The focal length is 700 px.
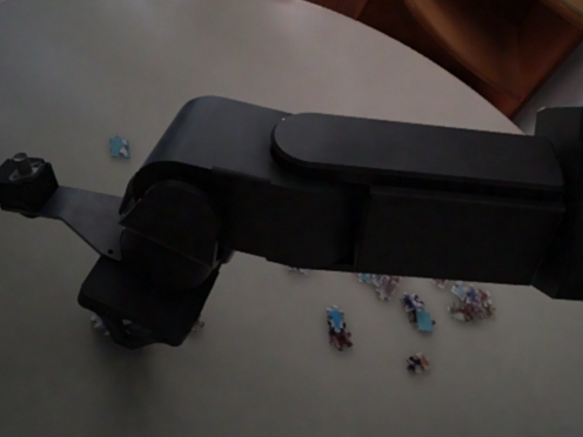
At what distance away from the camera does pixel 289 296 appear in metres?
0.60

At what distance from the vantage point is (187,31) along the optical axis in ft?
2.46

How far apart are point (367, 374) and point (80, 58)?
1.253 feet

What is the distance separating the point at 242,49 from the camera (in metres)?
0.77

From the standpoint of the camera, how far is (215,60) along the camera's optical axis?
2.423 ft

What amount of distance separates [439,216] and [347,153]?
0.06 metres

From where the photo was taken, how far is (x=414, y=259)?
0.37 meters

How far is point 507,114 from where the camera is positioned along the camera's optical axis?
6.226 ft

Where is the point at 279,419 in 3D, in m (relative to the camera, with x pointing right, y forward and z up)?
(-0.008, 0.528, -0.149)

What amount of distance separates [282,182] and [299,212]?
0.02 meters

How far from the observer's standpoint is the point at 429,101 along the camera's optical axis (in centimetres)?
85.2

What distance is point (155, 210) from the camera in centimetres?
36.7

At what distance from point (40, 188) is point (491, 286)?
0.45m

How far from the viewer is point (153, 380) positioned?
20.12 inches

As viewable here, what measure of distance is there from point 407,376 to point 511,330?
145mm

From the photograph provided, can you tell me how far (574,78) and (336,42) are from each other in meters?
1.05

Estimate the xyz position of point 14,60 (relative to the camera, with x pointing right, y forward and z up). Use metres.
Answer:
(-0.233, 0.635, 0.135)

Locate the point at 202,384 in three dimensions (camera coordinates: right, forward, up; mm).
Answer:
(-62, 522, -120)

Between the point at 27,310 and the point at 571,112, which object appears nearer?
the point at 571,112
